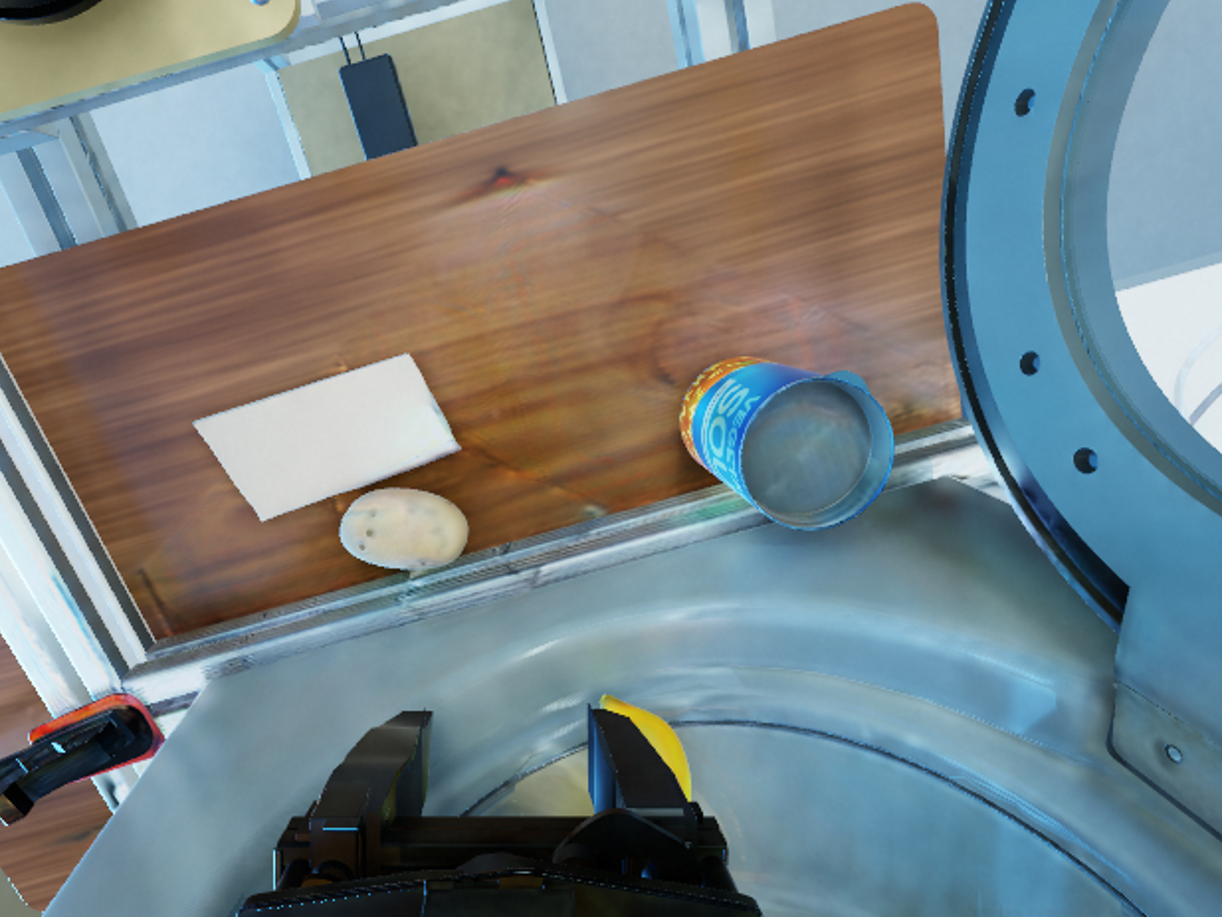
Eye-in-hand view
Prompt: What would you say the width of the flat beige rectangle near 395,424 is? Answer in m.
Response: About 0.057 metres across.

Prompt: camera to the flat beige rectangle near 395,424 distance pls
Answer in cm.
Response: I'd estimate 31.5 centimetres.

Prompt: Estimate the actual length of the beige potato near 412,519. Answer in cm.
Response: 6.2 centimetres, roughly.

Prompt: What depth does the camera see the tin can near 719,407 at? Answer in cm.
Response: About 27.4 centimetres from the camera.

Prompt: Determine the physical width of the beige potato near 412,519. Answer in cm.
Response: About 3.9 centimetres across.

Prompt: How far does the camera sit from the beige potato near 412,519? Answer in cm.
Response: Around 30.1 centimetres.

